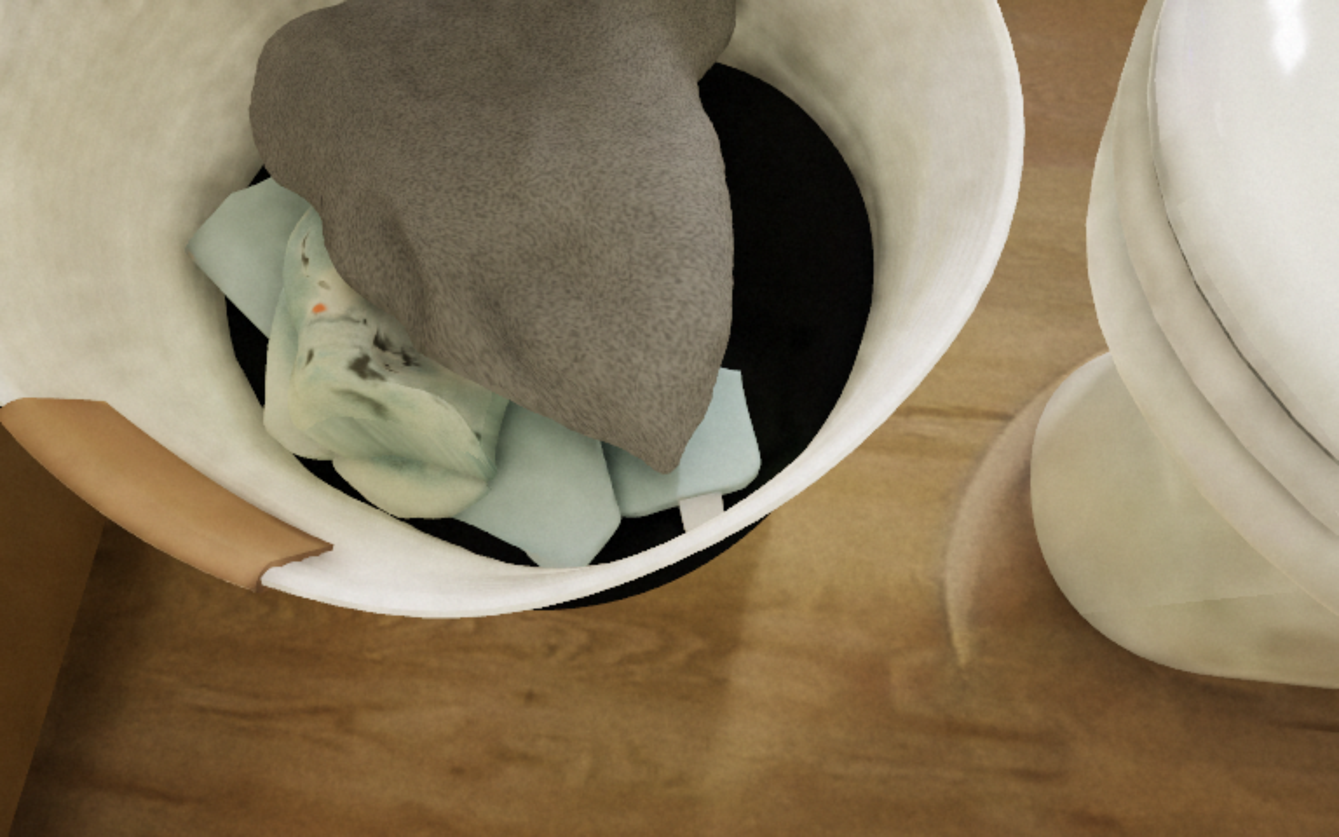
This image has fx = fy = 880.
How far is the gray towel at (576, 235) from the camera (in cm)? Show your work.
Real span ≈ 17.7 cm
Opposite edges: (322, 234), (733, 237)
Span in the image = √((733 - 322)² + (237 - 234)²) = 411 px
Depth = focal length × real span / span in the image = 880 × 17.7 / 411 = 37.9 cm
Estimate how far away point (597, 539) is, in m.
0.414
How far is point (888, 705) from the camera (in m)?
0.579
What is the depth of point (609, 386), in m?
0.373
